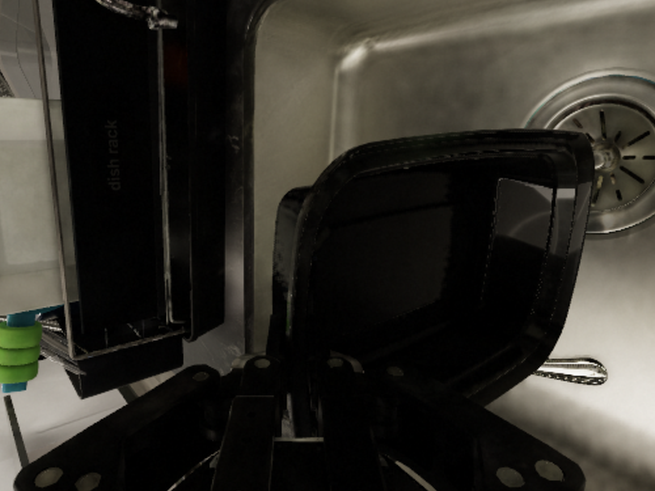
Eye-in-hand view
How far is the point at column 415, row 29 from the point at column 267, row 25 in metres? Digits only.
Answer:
0.143
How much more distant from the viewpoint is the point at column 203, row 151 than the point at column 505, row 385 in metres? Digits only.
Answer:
0.161
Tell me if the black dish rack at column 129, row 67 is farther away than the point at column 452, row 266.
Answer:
Yes.
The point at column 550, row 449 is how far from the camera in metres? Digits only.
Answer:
0.108
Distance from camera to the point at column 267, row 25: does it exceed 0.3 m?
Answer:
Yes.
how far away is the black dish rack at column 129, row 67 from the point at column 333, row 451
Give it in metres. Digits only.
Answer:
0.390
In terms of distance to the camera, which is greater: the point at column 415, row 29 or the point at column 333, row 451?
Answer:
point at column 415, row 29
